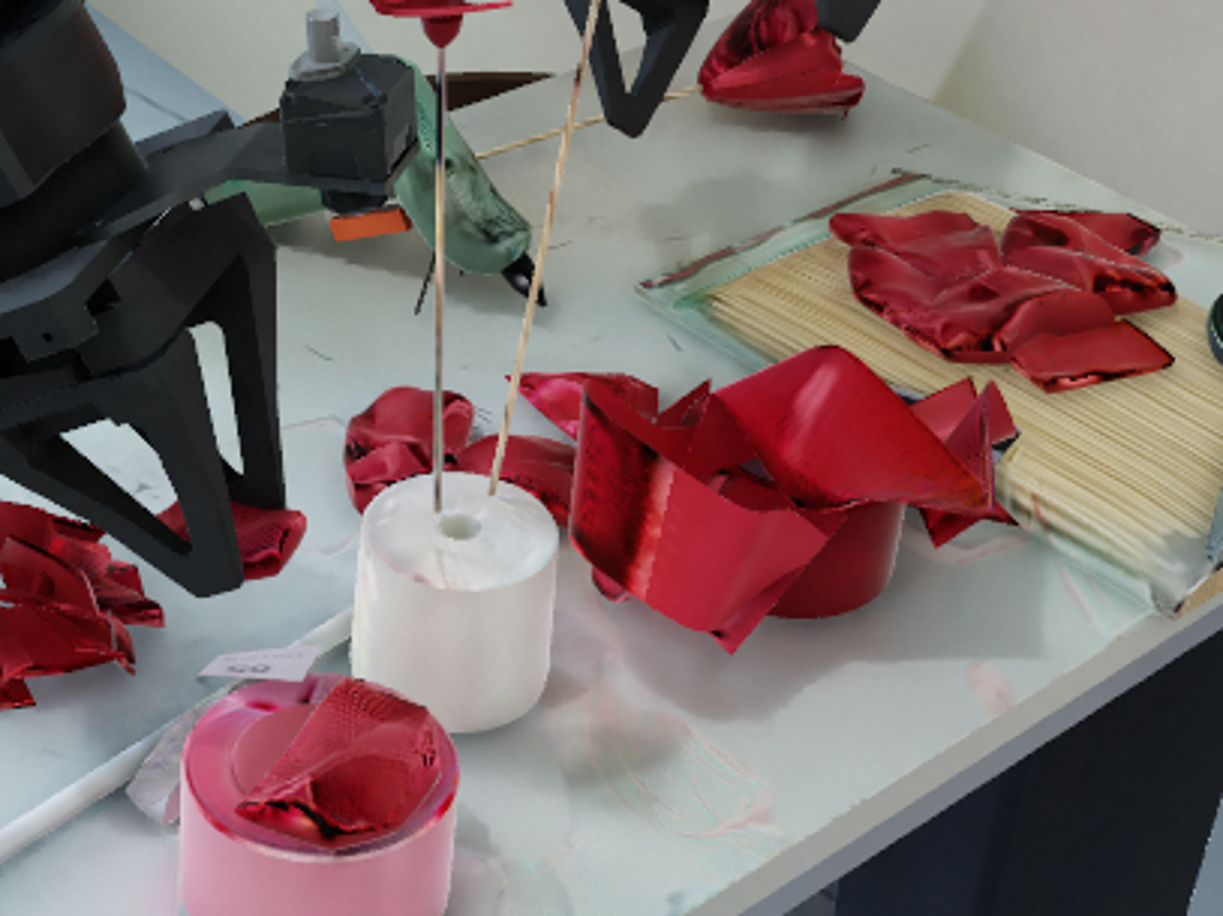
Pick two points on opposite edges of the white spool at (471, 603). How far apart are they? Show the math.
Real size ≈ 5.9 cm
Opposite edges: (354, 593), (552, 610)
Apparent size = √((552 - 354)² + (610 - 593)²) = 199 px
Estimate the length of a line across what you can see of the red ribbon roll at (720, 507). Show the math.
Real size ≈ 13.1 cm
Opposite edges: (568, 529), (994, 468)
Apparent size = √((994 - 568)² + (529 - 468)²) = 430 px
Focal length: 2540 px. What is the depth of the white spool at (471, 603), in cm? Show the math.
Distance from the camera = focal length · real size / apparent size = 2540 · 5.9 / 199 = 75.3 cm
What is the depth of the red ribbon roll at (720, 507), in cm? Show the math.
Distance from the camera = focal length · real size / apparent size = 2540 · 13.1 / 430 = 77.4 cm
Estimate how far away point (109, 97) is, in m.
0.60
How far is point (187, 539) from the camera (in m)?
0.66
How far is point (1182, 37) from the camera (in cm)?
162.7
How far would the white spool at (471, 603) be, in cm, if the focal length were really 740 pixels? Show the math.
Distance from the camera = focal length · real size / apparent size = 740 · 5.9 / 199 = 21.9 cm
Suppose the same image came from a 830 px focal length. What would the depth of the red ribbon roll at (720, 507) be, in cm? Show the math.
Distance from the camera = focal length · real size / apparent size = 830 · 13.1 / 430 = 25.3 cm
